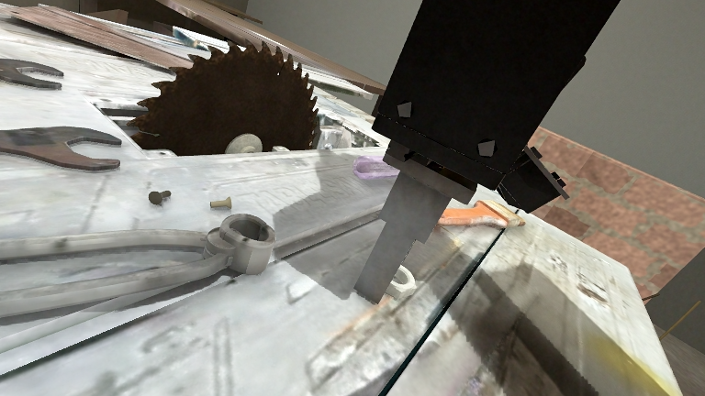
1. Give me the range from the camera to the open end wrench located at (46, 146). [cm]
18.2 centimetres.
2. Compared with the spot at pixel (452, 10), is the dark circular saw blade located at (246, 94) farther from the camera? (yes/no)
Yes.
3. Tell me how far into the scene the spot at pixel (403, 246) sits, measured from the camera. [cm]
15.7 centimetres.
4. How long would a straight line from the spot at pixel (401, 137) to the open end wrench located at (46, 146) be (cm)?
20.8 centimetres.
